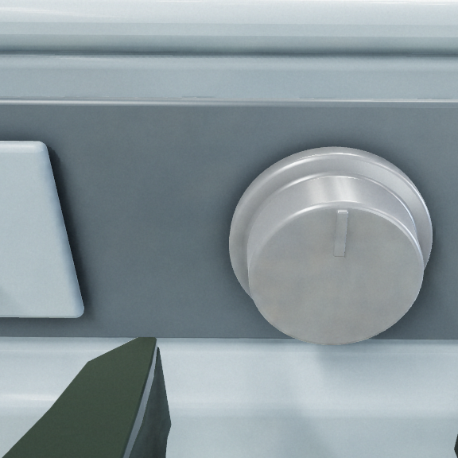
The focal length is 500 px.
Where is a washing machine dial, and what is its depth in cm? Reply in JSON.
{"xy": [366, 258], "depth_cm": 10.6}
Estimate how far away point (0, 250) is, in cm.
12.2
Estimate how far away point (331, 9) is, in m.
0.10
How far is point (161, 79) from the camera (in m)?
0.11
